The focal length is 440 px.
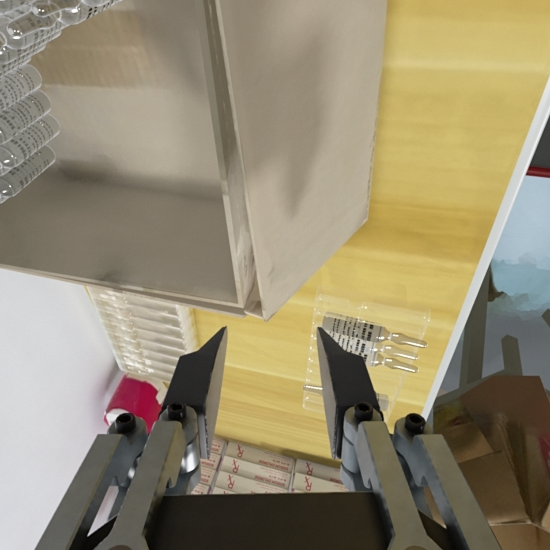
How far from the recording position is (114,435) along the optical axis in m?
0.103

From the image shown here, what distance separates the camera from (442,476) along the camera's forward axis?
92mm

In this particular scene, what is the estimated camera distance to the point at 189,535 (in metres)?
0.087

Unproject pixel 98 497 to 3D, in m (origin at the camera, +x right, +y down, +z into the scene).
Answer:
(-0.036, 0.046, 0.091)

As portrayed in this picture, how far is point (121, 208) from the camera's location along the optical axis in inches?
13.75

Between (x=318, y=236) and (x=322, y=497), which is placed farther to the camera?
(x=318, y=236)

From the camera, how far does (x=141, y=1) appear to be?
0.264m

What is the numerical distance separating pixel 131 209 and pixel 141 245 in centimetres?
4.9

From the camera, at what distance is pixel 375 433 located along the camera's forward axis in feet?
0.341

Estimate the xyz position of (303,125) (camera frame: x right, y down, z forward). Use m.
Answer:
(0.013, -0.068, 0.202)

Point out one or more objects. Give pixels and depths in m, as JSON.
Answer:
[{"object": "clear glass vial", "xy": [356, 329], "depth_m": 0.396}]

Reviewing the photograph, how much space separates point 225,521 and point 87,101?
31.8 centimetres

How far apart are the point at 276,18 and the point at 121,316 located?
0.380m

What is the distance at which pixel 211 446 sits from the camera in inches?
5.39

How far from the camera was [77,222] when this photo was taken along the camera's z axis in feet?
1.110

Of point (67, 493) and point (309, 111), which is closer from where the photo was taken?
point (67, 493)

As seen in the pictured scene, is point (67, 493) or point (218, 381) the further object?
point (218, 381)
